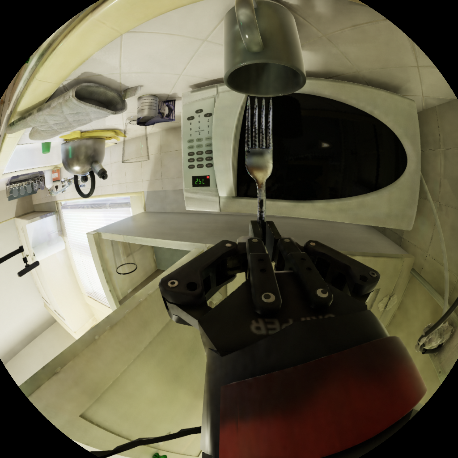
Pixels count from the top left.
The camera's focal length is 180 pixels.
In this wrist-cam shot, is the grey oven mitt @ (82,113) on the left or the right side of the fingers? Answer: left
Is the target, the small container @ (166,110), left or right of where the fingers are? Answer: left
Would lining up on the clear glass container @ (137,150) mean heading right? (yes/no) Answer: No.
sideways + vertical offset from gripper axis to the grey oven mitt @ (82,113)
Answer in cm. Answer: left 29.9, up 17.8
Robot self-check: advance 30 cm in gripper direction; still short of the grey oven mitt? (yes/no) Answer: No.
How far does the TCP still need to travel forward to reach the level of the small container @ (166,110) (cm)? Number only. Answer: 28.0
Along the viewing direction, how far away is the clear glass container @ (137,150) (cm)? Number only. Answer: 43.0
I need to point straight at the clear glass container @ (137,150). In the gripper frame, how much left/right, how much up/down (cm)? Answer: left 28.9, up 9.0
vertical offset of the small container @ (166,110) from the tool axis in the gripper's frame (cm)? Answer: up 18.1
